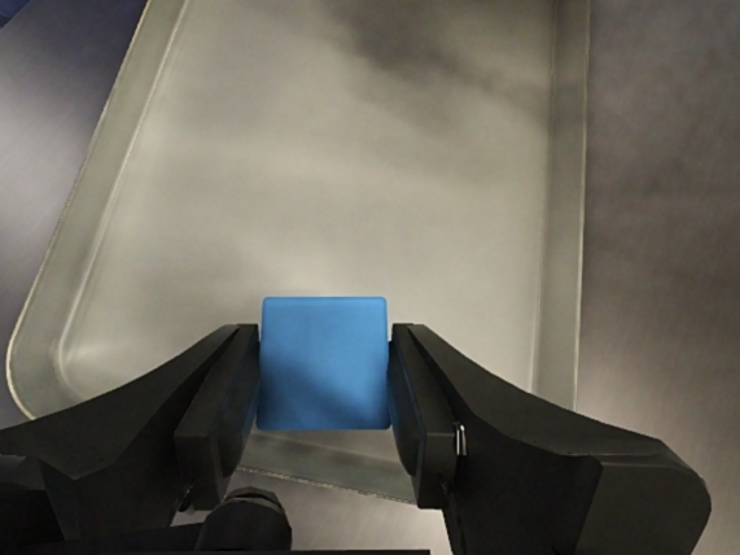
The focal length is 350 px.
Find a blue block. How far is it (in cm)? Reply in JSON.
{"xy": [341, 350], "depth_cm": 10.0}
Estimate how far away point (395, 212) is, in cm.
19.2
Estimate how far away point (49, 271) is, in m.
0.165
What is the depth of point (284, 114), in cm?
20.4
